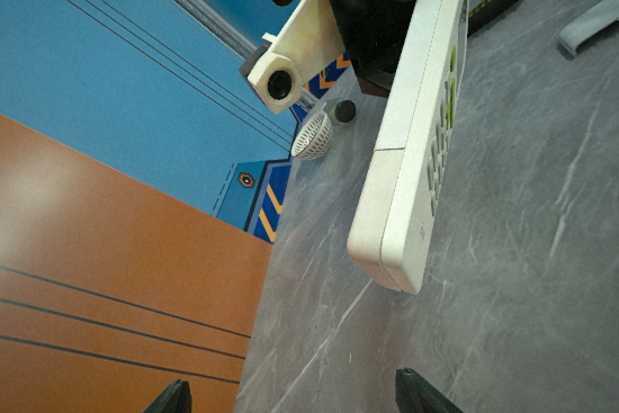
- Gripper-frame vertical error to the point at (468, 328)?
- 4 cm down.
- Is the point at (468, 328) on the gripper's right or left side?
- Right.
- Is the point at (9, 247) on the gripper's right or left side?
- Left.
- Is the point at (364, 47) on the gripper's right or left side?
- Right.
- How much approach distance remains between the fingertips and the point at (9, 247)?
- 24 cm.
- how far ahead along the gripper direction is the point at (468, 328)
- 8 cm.
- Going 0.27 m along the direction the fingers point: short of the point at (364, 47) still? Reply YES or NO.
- NO.
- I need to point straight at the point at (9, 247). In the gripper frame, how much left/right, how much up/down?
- 37 cm left, then 5 cm down.
